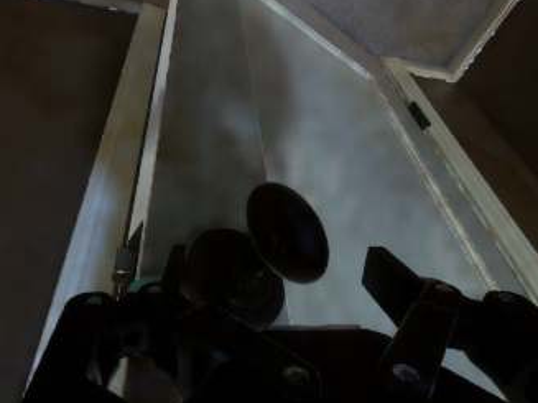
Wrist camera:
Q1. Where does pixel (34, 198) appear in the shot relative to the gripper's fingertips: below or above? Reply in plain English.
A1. Pixel (34, 198) appears above the gripper's fingertips in the shot.

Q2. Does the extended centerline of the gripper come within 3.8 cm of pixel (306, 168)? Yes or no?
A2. no

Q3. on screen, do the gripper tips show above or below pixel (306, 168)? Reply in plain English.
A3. In the picture, the gripper tips are below pixel (306, 168).

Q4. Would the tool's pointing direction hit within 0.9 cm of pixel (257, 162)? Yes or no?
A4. no

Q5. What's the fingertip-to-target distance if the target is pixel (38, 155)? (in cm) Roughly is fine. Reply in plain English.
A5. Around 44 cm, I'd say.

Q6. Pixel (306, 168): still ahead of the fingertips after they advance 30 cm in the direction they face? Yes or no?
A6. no

